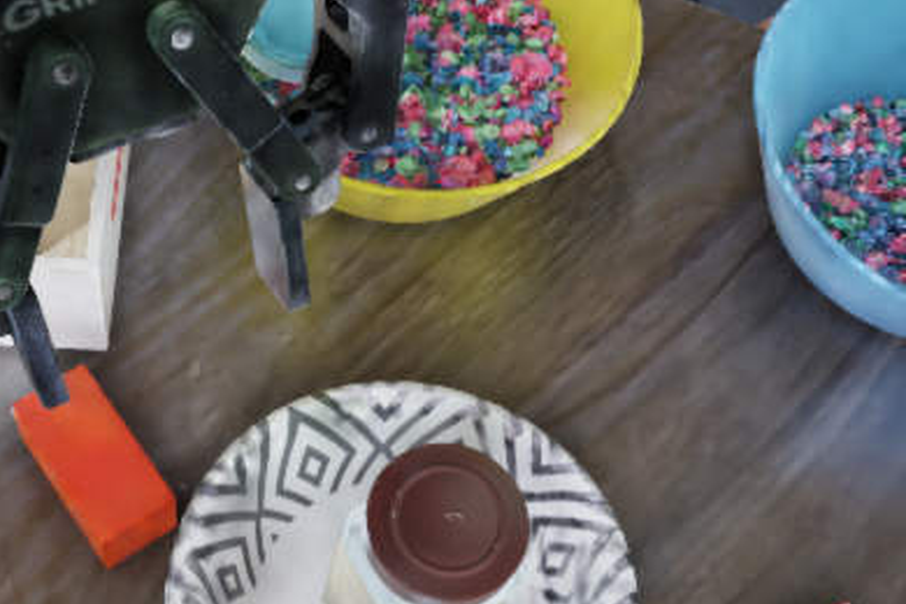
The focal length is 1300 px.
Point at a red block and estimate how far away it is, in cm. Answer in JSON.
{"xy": [77, 463], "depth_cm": 43.3}
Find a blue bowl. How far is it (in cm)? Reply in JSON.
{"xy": [849, 33], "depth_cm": 53.6}
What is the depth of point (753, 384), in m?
0.498
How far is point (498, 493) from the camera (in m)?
0.351
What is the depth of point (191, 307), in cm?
49.7
